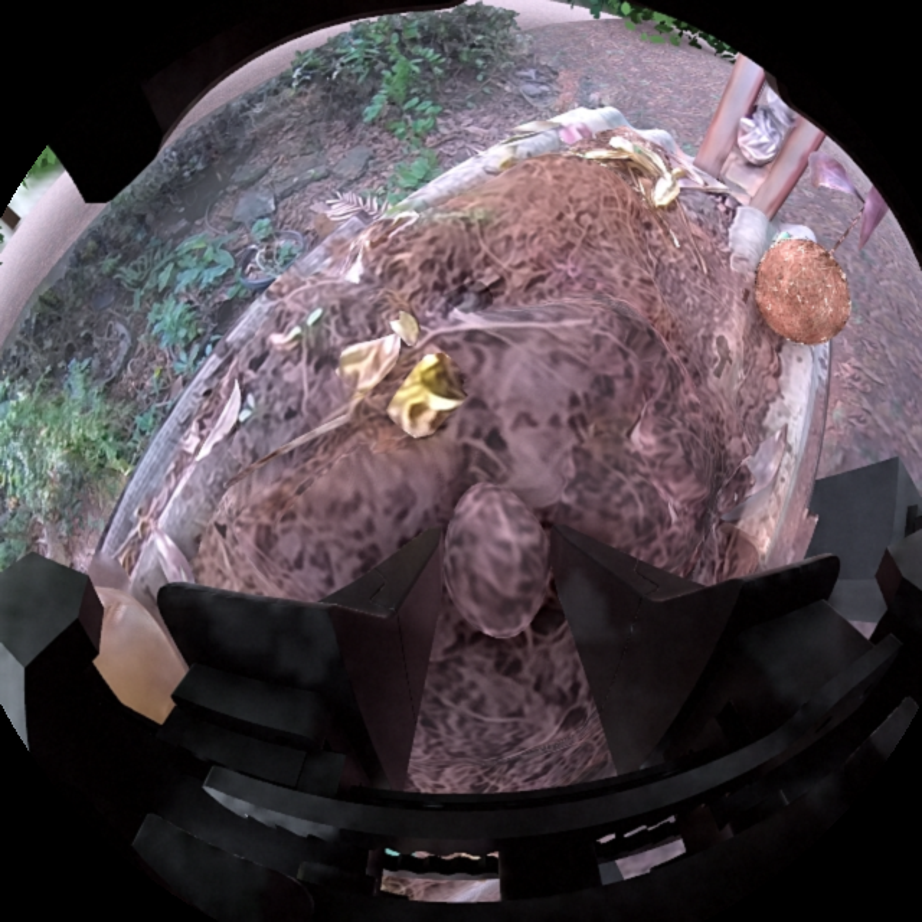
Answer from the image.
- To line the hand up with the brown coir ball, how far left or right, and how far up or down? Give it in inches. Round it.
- Go 8 in right and 5 in up.
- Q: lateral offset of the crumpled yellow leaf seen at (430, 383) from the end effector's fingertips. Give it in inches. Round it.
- Approximately 1 in left.
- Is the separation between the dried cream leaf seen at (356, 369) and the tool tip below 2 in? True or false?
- False
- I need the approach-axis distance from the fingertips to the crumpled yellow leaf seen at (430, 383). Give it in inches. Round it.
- Roughly 2 in.
